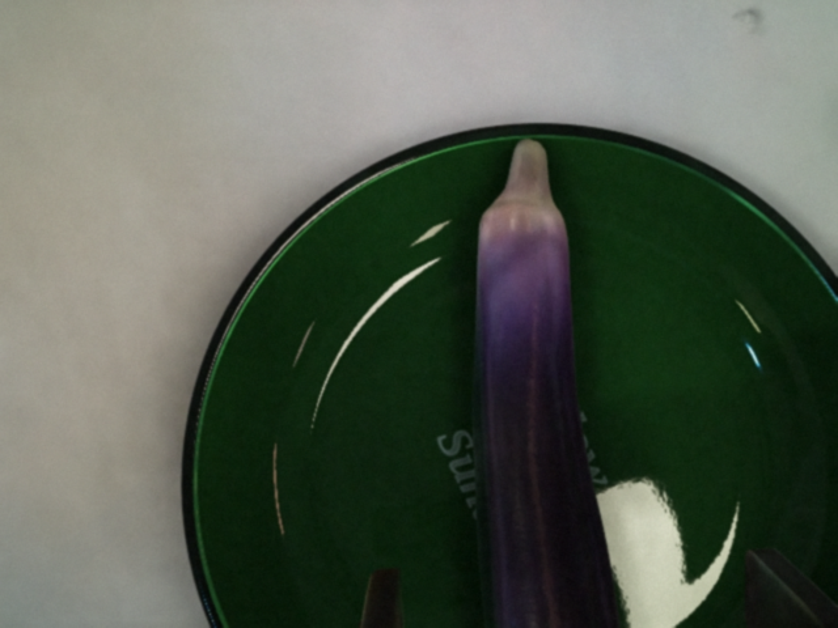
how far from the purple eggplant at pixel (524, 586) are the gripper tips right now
1.0 inches

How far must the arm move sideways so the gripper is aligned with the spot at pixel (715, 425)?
right by 2.5 inches

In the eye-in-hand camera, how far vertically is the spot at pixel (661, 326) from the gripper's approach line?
up by 2.2 inches

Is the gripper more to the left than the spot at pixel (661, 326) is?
yes

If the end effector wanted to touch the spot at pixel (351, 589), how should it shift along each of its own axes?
left by 2.4 inches, down by 1.3 inches, forward by 2.4 inches

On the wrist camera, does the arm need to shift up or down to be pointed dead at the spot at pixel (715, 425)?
up

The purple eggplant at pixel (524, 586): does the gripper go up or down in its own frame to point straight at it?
down

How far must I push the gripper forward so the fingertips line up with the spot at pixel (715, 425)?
2.9 inches

